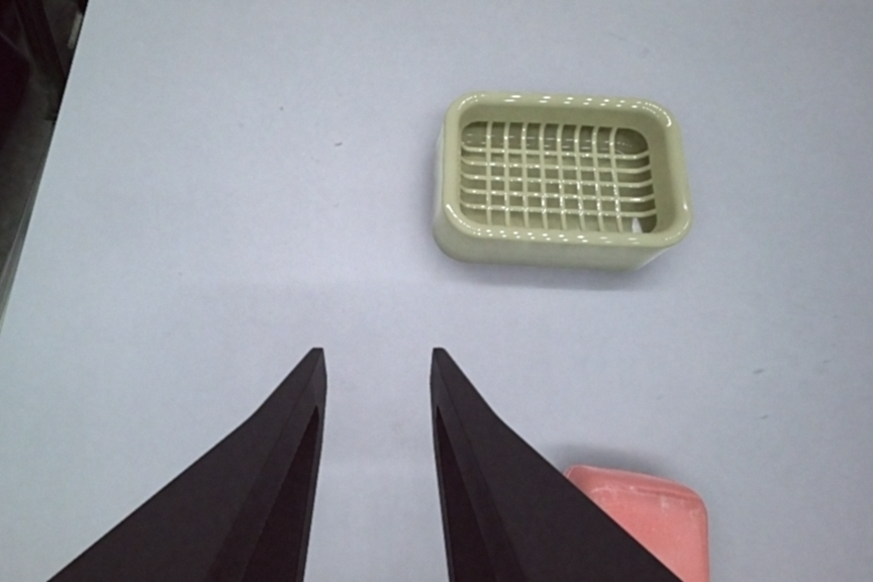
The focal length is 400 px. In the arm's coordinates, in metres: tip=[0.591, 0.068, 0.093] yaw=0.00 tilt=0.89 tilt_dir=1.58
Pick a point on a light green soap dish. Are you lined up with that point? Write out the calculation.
Light green soap dish: at (594, 254)
Spot straight below the gripper: (383, 379)
Gap right in the picture ≈ 0.106 m
Gap up in the picture ≈ 0.061 m
Picture right, in the arm's axes = (cos(yaw), sin(yaw)) = (cos(0.00), sin(0.00)) = (1.000, 0.000)
Picture up, in the arm's axes = (-sin(yaw), cos(yaw)) = (0.000, 1.000)
Move = gap right * picture right + gap up * picture up = 0.106 * (1.000, 0.000) + 0.061 * (0.000, 1.000) = (0.106, 0.061) m
New position = tip + move = (0.591, 0.068) + (0.106, 0.061) = (0.697, 0.129) m
Distance to move = sqrt(0.106^2 + 0.061^2) = 0.122 m
Lined up (within 0.02 m)? 0.122 >= 0.02, so no
